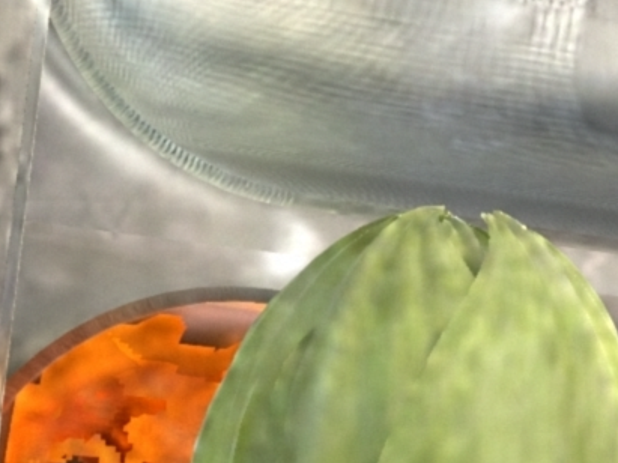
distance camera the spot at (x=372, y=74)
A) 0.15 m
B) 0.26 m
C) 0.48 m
C)
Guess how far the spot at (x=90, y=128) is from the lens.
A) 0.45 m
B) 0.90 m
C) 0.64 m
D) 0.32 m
D)
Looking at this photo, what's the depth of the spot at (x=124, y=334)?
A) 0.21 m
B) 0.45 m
B)
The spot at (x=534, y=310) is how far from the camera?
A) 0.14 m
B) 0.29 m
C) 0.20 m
C)
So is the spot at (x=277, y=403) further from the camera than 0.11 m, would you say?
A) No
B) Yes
B)
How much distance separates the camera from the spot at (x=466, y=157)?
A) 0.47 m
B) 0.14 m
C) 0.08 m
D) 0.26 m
A)
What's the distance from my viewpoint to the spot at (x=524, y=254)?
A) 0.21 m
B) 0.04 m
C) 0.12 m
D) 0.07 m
A)
